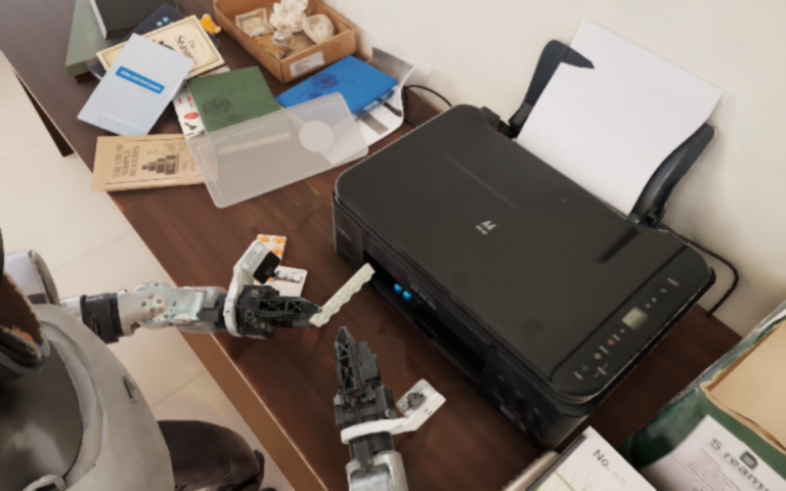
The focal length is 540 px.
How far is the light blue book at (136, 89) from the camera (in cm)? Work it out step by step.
Physical size ~ 20.3 cm
Endpoints: (108, 130), (166, 47)
Apparent size = sqrt((166 - 108)**2 + (130 - 47)**2) = 101 px
Depth = focal length * physical size / apparent size = 540 * 20.3 / 101 = 108.5 cm
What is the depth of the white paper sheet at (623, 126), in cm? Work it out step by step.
Physical size ~ 20.7 cm
Endpoints: (547, 84), (671, 153)
Apparent size = sqrt((671 - 547)**2 + (153 - 84)**2) = 142 px
Depth = focal length * physical size / apparent size = 540 * 20.7 / 142 = 78.7 cm
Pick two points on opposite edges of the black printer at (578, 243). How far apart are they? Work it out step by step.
Physical size ~ 44.6 cm
Endpoints: (443, 112), (668, 331)
Apparent size = sqrt((668 - 443)**2 + (331 - 112)**2) = 314 px
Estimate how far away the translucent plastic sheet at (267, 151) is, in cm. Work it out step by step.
Physical size ~ 29.7 cm
Endpoints: (201, 175), (354, 120)
Apparent size = sqrt((354 - 201)**2 + (175 - 120)**2) = 163 px
Depth = focal length * physical size / apparent size = 540 * 29.7 / 163 = 98.4 cm
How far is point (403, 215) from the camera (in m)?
0.72
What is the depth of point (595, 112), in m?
0.79
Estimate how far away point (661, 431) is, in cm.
58.0
